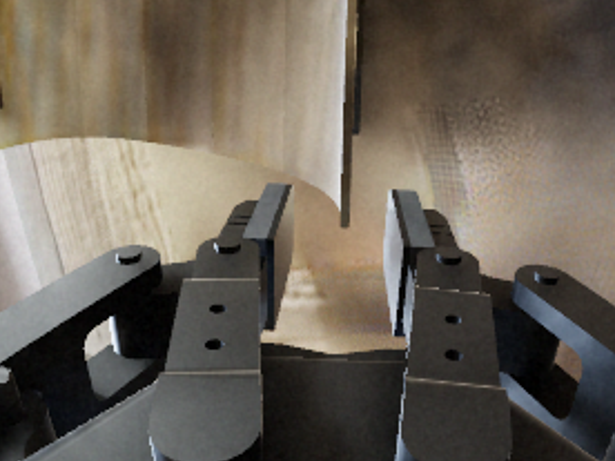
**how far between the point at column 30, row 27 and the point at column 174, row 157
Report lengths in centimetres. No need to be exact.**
approx. 10 centimetres

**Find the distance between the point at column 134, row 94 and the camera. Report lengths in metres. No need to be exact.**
approx. 0.26 metres

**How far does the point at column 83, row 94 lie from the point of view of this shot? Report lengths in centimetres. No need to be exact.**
approx. 27 centimetres

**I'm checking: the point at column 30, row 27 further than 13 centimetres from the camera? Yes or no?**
yes

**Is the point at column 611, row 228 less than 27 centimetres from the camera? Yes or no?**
yes

